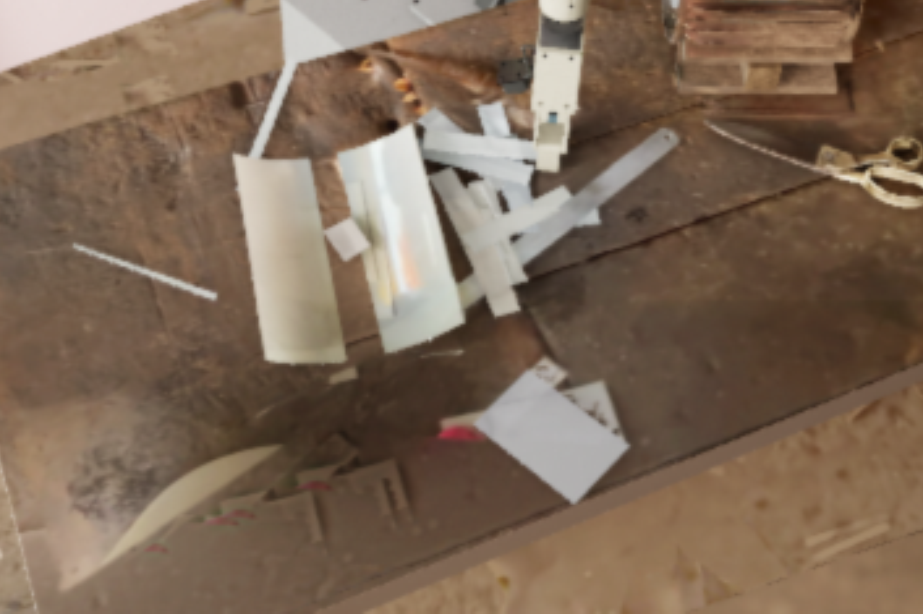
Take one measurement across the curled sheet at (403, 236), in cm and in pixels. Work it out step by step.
Real size ≈ 7.1 cm
Opposite edges: (369, 246), (441, 227)
Apparent size = √((441 - 369)² + (246 - 227)²) = 74 px
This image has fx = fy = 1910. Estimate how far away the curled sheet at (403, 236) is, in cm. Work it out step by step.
Depth = focal length × real size / apparent size = 1910 × 7.1 / 74 = 183.3 cm
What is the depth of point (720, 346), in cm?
169.4
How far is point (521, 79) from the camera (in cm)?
171.3
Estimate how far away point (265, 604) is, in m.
1.52
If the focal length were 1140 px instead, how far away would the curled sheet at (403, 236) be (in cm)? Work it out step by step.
Depth = focal length × real size / apparent size = 1140 × 7.1 / 74 = 109.4 cm
